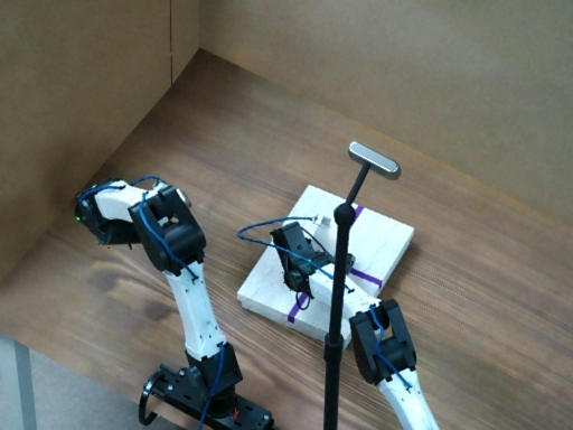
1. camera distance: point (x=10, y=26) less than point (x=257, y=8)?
yes
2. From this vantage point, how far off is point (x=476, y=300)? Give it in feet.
14.6 ft
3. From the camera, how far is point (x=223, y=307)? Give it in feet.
14.5 ft
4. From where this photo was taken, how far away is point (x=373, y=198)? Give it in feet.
15.1 ft
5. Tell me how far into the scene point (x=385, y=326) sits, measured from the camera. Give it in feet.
13.3 ft
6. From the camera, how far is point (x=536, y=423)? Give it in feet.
14.0 ft
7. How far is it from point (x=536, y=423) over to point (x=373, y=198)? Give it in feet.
2.0 ft
